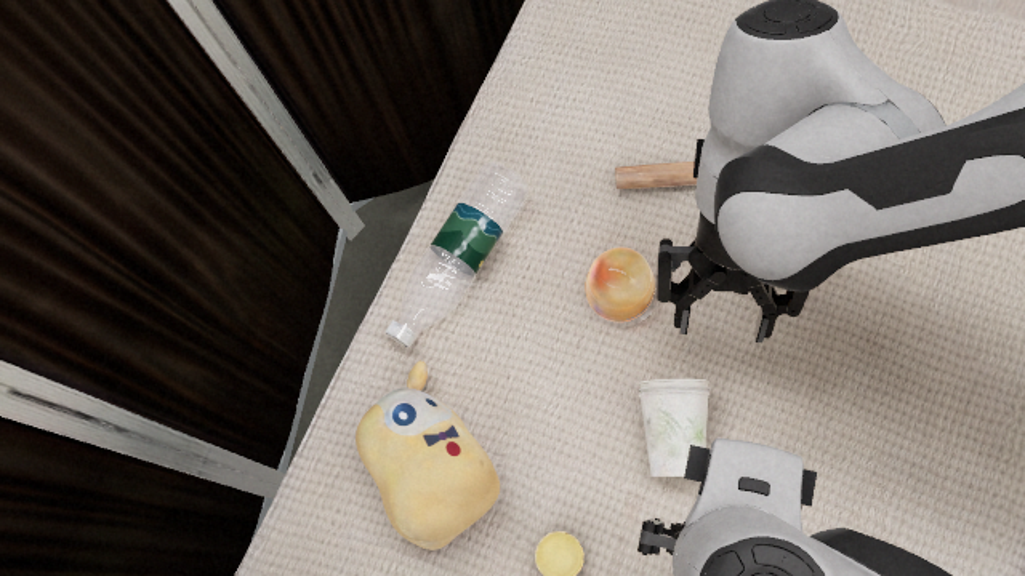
1. I'd like to know the width of the clear plastic bottle located at [476, 224].
(1) 0.029 metres
(2) 0.059 metres
(3) 0.014 metres
(4) 0.119 metres
2
2. Measure the clear plastic bottle located at [476, 224] for me, longest side.
(1) 0.220 metres
(2) 0.327 metres
1
3. Can I get the width of the yellow plush toy?
(1) 0.105 metres
(2) 0.059 metres
1
4. How long is the yellow plush toy please?
(1) 0.084 metres
(2) 0.152 metres
2
5. please estimate depth for the white cups located at [665, 421]
(1) 0.615 metres
(2) 0.930 metres
2
